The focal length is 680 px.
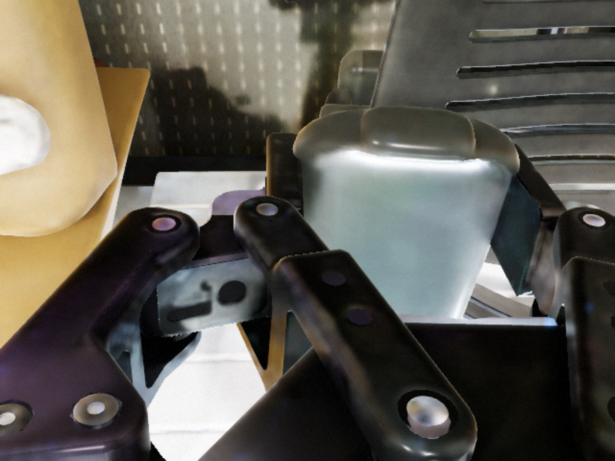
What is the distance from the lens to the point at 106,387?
8.5 centimetres

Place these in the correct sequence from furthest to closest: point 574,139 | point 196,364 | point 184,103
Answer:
point 184,103, point 196,364, point 574,139

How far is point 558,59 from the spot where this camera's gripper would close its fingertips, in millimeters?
328

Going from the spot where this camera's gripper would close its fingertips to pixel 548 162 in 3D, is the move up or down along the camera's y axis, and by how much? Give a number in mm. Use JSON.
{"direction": "up", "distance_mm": 35}

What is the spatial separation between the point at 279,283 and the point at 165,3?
32.79 inches

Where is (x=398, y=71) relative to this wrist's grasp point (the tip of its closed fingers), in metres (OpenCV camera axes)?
(0.035, -0.082, 0.244)

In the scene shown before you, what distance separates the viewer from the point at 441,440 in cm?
7.5

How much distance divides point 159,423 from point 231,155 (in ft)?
1.688

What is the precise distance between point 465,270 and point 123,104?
2.070 feet

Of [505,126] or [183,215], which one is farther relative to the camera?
[505,126]

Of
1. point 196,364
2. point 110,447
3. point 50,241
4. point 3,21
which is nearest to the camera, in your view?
point 110,447

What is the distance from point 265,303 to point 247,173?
2.428 ft

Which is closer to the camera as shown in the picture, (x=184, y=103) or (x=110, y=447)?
(x=110, y=447)

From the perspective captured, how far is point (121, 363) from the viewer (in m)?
0.106

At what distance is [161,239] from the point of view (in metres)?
0.115

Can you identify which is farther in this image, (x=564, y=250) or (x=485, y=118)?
(x=485, y=118)

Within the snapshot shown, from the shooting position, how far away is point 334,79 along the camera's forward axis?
3.081 ft

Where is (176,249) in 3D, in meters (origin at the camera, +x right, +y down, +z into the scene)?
(-0.022, 0.003, 0.114)

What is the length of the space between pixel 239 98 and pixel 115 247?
34.12 inches

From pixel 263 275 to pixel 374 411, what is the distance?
1.58 inches

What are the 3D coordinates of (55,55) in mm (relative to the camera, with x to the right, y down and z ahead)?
(-187, -130, 504)

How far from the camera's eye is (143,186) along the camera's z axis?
105.0 cm

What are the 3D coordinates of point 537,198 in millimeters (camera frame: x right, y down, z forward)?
(48, -7, 143)

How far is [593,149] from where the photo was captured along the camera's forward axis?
0.511 meters

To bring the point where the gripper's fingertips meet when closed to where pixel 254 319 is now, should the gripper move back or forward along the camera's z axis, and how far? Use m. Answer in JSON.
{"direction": "back", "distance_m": 0.044}

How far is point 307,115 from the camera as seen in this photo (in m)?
0.976

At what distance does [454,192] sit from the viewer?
0.504 feet
